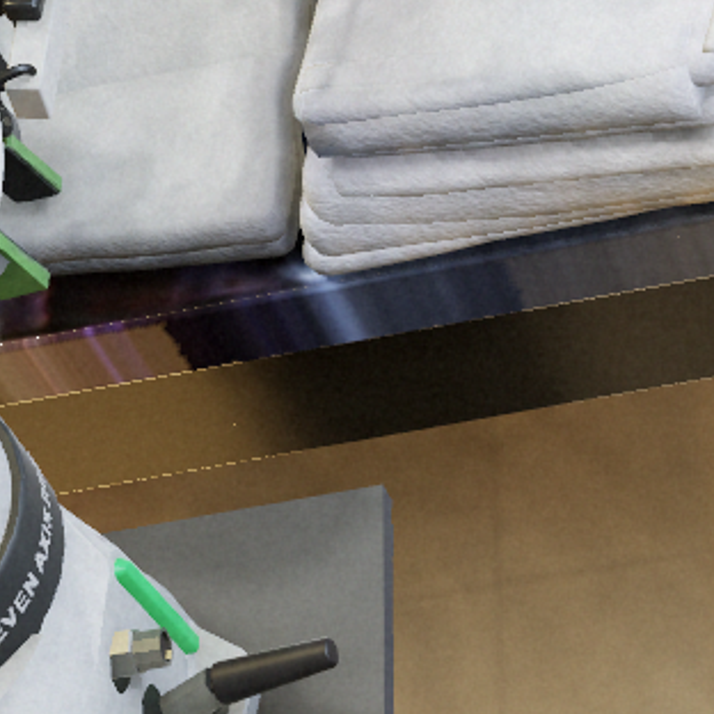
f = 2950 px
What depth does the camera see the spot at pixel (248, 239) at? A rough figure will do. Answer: I'd say 120 centimetres.
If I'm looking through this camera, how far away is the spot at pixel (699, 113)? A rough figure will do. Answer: It's roughly 108 centimetres from the lens.
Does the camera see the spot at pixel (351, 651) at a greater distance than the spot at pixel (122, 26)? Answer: no
